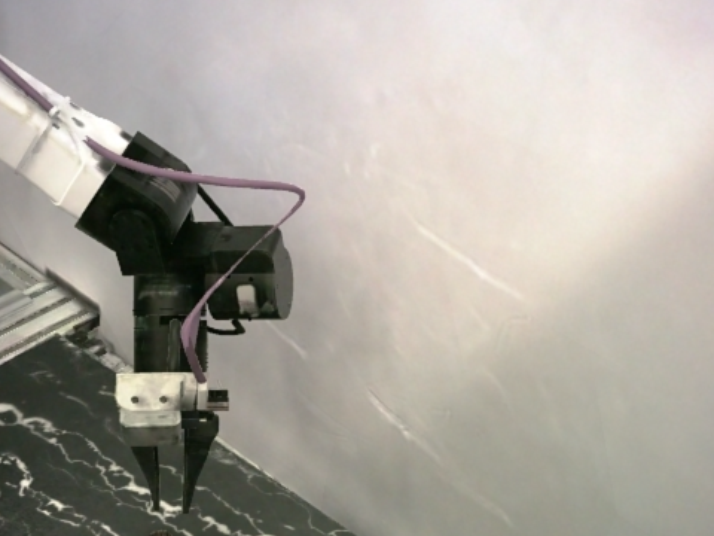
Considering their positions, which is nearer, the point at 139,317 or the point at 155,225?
the point at 155,225

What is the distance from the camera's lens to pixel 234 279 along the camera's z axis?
29.33 inches

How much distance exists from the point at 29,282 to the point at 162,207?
0.544 m

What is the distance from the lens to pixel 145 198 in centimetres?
70.0

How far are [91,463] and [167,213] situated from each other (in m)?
0.351

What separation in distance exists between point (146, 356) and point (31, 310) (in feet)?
1.393

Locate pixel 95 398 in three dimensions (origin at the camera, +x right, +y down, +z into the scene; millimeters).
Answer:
(-268, 134, 1018)

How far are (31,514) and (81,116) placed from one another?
385mm

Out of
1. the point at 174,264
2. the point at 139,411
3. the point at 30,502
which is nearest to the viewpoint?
the point at 139,411

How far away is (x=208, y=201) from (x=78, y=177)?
0.386 feet

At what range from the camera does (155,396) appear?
0.678 meters

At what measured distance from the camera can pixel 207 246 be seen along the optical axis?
0.743m

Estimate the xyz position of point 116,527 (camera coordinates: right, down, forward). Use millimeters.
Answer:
(-217, 234, 892)

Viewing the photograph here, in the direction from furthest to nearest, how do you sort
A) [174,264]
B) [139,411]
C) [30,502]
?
1. [30,502]
2. [174,264]
3. [139,411]

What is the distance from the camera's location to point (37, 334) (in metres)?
1.099

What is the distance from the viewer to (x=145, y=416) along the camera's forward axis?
66.9cm

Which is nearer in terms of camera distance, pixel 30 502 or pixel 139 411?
pixel 139 411

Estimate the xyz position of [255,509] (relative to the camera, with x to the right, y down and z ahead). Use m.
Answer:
(-0.096, 0.228, 0.932)

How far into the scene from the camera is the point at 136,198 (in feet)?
2.300

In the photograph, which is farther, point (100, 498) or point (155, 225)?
point (100, 498)

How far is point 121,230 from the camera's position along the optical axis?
27.96 inches

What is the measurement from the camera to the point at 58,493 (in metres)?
0.913

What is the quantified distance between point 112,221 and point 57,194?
4.4cm
